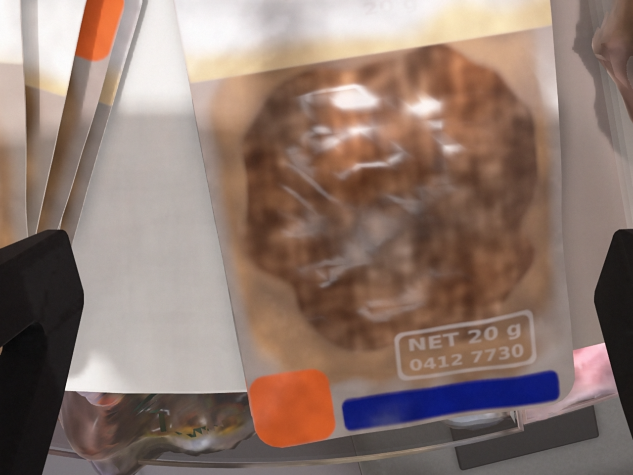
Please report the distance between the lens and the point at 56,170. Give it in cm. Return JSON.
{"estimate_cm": 14.5}
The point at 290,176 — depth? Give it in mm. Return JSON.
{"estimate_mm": 142}
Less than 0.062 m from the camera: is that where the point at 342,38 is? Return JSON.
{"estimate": false}
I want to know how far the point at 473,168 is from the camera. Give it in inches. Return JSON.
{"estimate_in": 5.6}
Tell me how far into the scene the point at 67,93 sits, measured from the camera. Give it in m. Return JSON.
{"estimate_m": 0.141}
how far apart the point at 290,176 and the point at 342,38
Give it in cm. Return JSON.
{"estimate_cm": 3.2}
